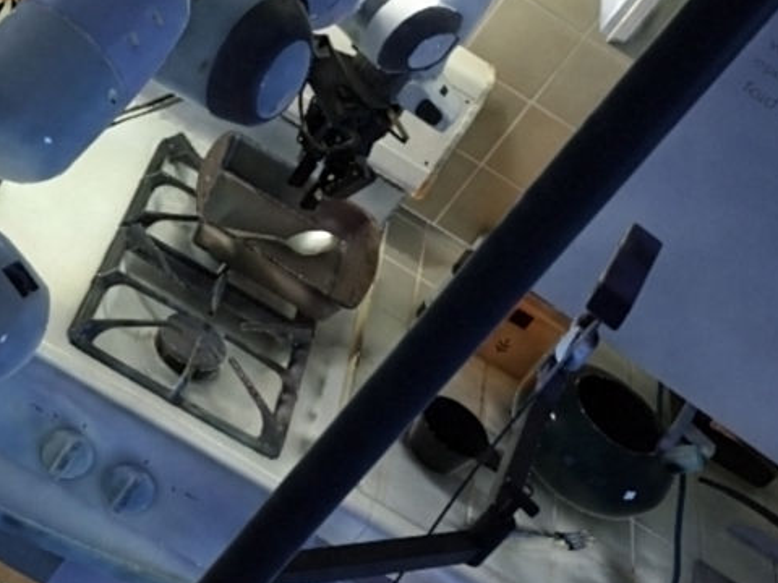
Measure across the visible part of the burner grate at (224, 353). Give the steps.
True size ≈ 25.9 cm
Edge pixels: (92, 278), (298, 396)
Apparent size = √((298 - 92)² + (396 - 278)²) = 237 px
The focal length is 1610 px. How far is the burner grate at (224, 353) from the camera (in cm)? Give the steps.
Distance = focal length · true size / apparent size = 1610 · 25.9 / 237 = 175.9 cm
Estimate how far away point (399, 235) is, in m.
2.12
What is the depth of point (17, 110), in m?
1.13
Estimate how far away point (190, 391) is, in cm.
173.8
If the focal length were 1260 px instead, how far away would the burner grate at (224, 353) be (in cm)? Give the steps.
Distance = focal length · true size / apparent size = 1260 · 25.9 / 237 = 137.7 cm
